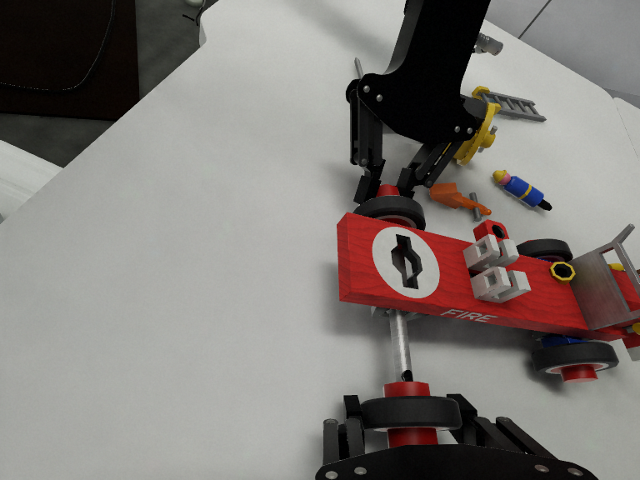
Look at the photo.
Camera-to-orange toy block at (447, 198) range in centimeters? 29.9 cm.
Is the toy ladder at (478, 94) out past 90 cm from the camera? No.
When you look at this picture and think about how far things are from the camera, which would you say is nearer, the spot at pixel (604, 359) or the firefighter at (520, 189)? The spot at pixel (604, 359).
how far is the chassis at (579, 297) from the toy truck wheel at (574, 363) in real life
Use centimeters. 4.5 cm.
